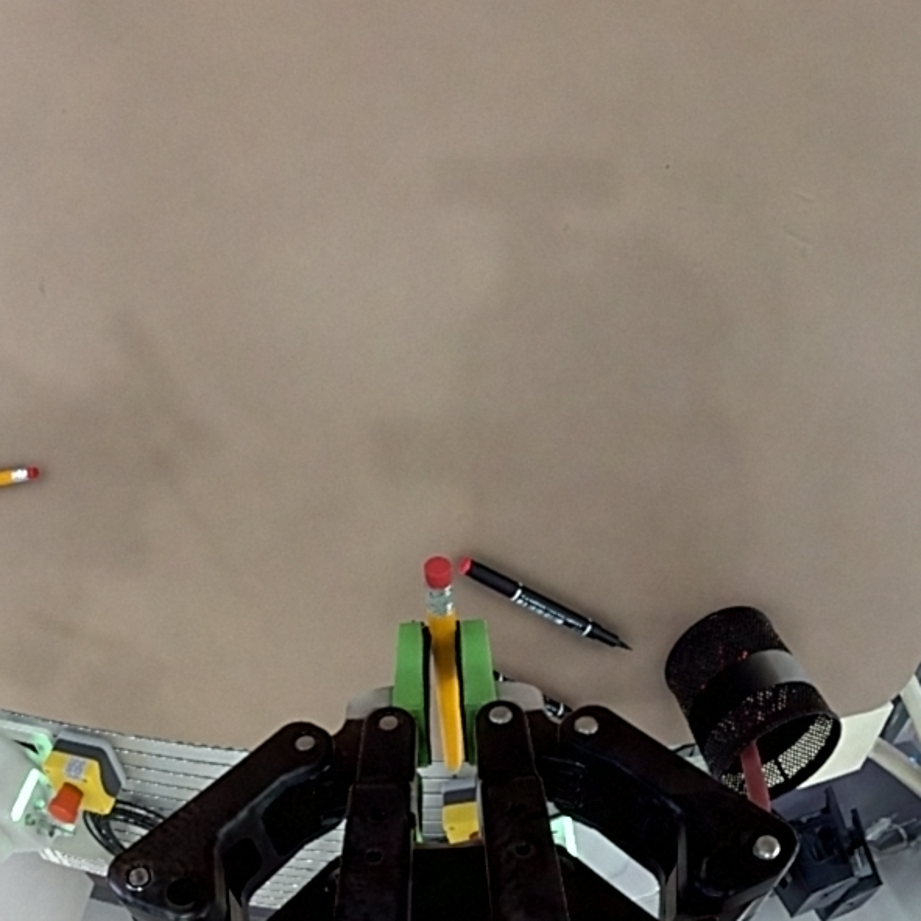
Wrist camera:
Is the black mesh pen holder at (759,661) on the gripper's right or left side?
Compared with the jaws, the black mesh pen holder at (759,661) is off to the right.
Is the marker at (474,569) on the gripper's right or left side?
Compared with the jaws, the marker at (474,569) is off to the right.
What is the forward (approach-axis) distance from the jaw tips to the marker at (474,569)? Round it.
To be level with the marker at (474,569), the gripper must still advance 13cm.
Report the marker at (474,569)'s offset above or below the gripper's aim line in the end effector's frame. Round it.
For the arm to point straight at the marker at (474,569), its up/down shift in the gripper's frame is 4cm down.
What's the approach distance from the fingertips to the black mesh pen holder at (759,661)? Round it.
In the gripper's forward direction, the gap from the tips to the black mesh pen holder at (759,661) measures 9cm.
